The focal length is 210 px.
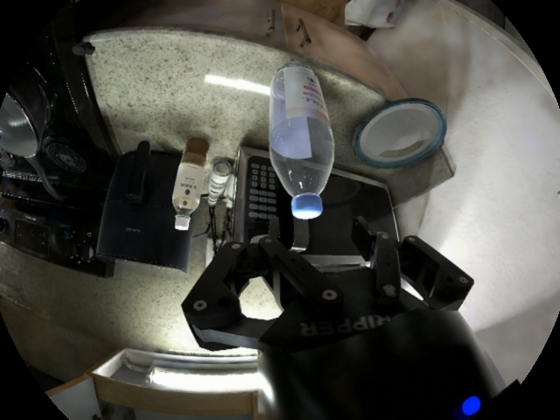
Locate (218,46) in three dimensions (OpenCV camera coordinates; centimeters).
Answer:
(-9.7, -25.6, 24.0)

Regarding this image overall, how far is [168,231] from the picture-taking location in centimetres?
41.6

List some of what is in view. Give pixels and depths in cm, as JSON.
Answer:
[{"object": "clear water bottle", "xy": [298, 142], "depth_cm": 20.4}, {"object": "round plate", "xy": [381, 128], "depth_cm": 41.2}]

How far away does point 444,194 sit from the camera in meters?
0.432

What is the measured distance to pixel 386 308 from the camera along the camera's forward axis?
0.221ft

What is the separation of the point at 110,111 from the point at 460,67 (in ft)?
3.078

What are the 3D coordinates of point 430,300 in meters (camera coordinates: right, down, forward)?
(0.072, 0.044, 0.073)

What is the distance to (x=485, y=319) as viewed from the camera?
0.821 feet

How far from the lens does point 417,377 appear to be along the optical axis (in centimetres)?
2.3

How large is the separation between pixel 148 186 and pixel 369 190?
587 mm

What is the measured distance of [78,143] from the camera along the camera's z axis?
0.310 m

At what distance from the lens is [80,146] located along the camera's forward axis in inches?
12.61

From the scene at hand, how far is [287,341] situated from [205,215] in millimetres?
735

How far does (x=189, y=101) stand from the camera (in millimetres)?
339

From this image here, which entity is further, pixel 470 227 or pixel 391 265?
pixel 470 227

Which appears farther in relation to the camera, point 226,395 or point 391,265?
point 226,395

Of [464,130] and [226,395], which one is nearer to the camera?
[226,395]

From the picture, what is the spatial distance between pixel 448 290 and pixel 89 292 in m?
0.883
